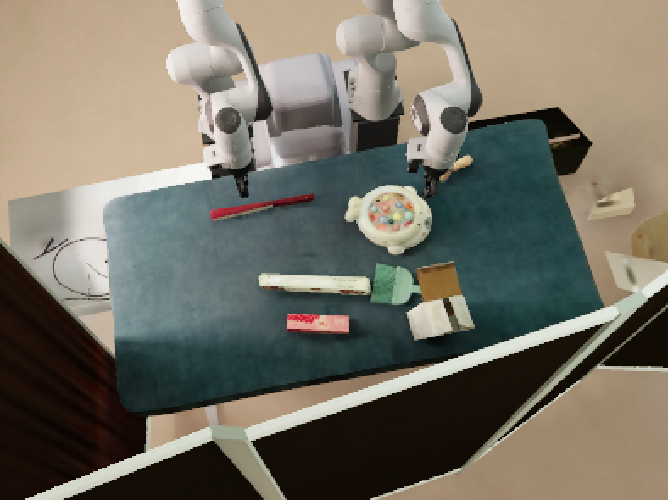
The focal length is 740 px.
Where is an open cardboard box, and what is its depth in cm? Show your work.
Location: (438, 282)
Endpoints: (429, 266), (443, 333)
Apparent size = sqrt((443 - 429)^2 + (333 - 266)^2) = 68 px
Real size ≈ 19.3 cm
Depth = focal length * real size / apparent size = 740 * 19.3 / 68 = 210.0 cm
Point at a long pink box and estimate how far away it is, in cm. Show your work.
Location: (294, 322)
Endpoints: (286, 322), (349, 325)
Apparent size = sqrt((349 - 286)^2 + (325 - 322)^2) = 63 px
Real size ≈ 18.1 cm
Depth = focal length * real size / apparent size = 740 * 18.1 / 63 = 212.6 cm
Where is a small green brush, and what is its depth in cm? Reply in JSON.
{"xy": [392, 283], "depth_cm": 221.1}
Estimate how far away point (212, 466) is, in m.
1.30
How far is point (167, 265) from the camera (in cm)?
231.4
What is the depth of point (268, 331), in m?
2.20
